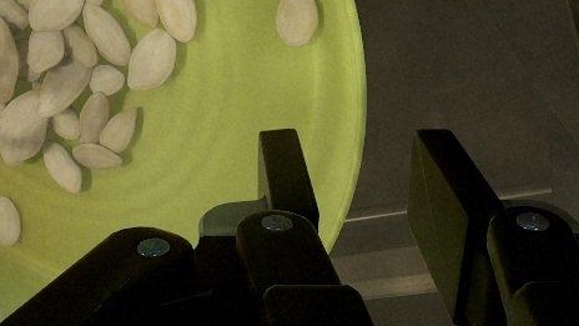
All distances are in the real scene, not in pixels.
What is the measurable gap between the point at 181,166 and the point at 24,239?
2.72 inches

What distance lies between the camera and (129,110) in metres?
0.229

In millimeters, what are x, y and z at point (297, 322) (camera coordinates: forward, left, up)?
(96, -1, -18)

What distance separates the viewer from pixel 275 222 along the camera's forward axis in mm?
125

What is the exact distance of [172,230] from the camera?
0.243 m

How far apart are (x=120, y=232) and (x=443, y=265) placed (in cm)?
5.9

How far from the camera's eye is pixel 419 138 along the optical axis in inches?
6.46

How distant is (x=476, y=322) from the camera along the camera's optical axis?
0.457 feet

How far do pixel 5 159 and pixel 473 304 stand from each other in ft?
0.527

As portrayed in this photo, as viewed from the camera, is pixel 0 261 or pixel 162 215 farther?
pixel 0 261

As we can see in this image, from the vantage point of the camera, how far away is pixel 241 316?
0.123 meters

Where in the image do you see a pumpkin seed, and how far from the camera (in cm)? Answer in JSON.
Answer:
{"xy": [9, 232], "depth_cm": 26.6}

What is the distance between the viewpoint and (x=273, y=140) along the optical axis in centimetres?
16.1

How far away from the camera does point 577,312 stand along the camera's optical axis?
0.330 feet

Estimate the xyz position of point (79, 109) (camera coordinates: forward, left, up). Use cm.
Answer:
(23.8, 6.0, 1.5)

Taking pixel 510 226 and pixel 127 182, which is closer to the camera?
pixel 510 226

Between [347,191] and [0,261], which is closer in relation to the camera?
[347,191]

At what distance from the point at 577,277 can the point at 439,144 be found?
0.164 ft
